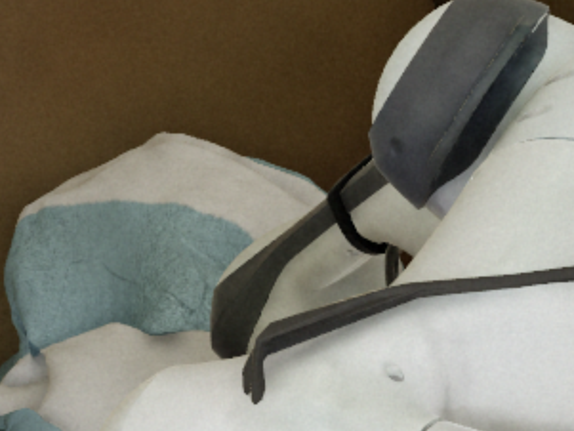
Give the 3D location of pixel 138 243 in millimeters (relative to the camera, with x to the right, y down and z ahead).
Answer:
(-87, 16, 2696)

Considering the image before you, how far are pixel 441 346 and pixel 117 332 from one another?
0.904 m

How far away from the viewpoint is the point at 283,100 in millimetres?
2917

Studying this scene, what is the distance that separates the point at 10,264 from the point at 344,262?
0.462 metres

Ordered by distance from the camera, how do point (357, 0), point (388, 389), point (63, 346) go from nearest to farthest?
point (388, 389) < point (63, 346) < point (357, 0)

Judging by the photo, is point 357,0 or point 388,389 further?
point 357,0

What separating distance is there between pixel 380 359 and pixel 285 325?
0.126ft

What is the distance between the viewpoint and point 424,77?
1.975 m

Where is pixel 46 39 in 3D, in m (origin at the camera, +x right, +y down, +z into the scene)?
(-0.145, -0.106, 2.776)

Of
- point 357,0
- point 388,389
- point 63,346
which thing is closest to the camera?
point 388,389

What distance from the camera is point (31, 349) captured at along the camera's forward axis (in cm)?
270.7

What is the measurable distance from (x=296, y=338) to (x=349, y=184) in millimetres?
515

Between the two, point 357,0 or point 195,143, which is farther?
point 357,0

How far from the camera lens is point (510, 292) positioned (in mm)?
1778

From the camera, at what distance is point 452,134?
1.954m

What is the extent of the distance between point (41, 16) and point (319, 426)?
1084mm

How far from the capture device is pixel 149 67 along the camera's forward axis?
111.57 inches

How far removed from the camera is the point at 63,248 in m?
2.718

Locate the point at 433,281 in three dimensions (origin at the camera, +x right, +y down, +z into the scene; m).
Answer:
(0.056, 0.025, 1.769)

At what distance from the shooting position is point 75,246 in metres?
2.716

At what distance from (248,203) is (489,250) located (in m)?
0.910

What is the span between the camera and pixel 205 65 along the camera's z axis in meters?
2.864
